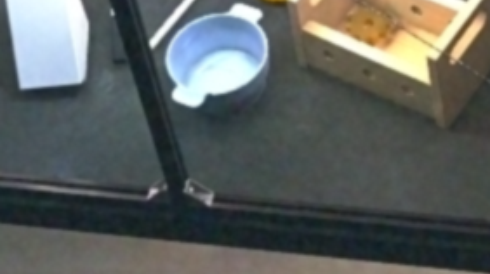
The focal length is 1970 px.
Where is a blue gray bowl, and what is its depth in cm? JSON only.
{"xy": [212, 70], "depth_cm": 232.6}
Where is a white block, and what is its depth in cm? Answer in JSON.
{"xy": [42, 19], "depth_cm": 228.7}
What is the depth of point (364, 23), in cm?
233.1
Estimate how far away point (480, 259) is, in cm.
213.8
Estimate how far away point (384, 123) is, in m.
2.250
